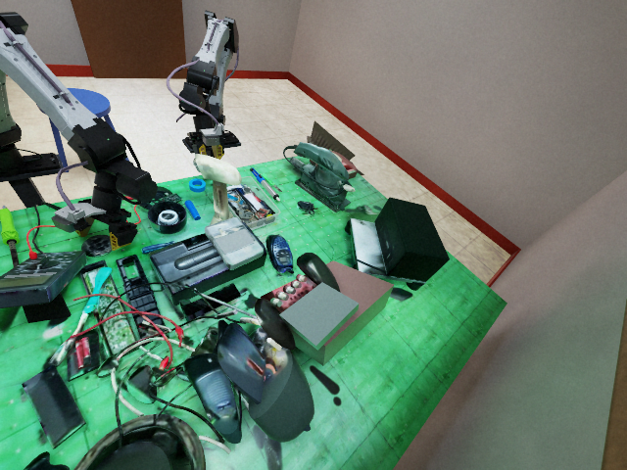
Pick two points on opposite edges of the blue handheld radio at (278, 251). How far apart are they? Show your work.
True span ≈ 11.7 cm
Edges: (274, 235), (285, 271)
Span in the image = √((285 - 274)² + (271 - 235)²) = 38 px
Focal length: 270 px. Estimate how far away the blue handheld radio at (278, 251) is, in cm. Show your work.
Distance from the camera = focal length × true span / span in the image = 270 × 11.7 / 38 = 83.1 cm
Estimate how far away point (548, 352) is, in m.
0.62
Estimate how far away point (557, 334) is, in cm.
66.3
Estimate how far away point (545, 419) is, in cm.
45.4
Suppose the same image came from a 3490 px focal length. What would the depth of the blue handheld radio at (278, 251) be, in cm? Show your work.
Distance from the camera = focal length × true span / span in the image = 3490 × 11.7 / 38 = 1074.6 cm
